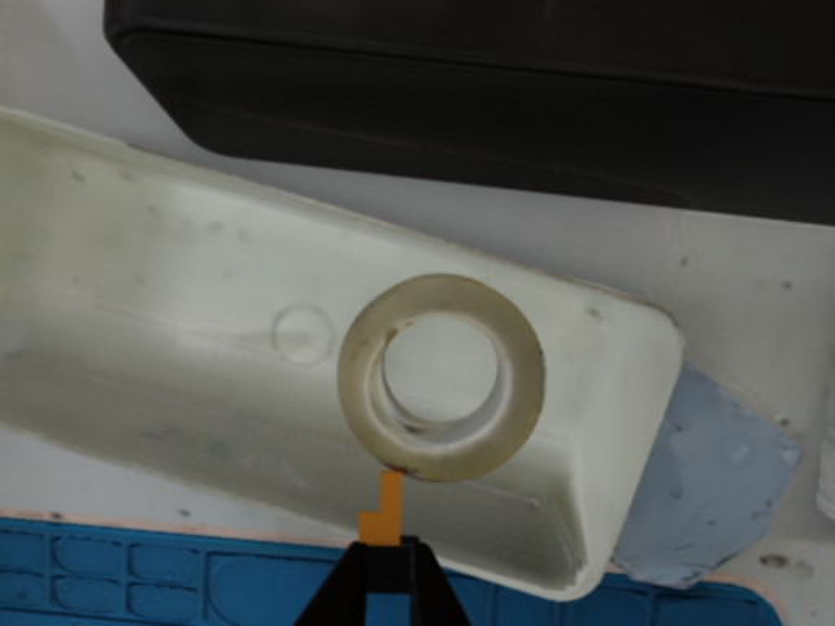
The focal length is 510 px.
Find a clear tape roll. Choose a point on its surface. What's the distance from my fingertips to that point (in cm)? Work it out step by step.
Where the fingertips would meet: at (389, 567), depth ≈ 10.1 cm
Clear tape roll: at (403, 450), depth ≈ 15.3 cm
Ahead = object depth - fingertip depth = 15.3 - 10.1 = 5.2 cm
Right of the fingertips ≈ 0.1 cm
Down from the fingertips ≈ -0.9 cm
Straight-line distance = √(ahead² + right² + down²) = √(5.2² + 0.1² + (-0.9)²) = 5.3 cm
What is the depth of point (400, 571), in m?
0.10
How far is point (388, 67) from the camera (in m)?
0.11
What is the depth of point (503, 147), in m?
0.14
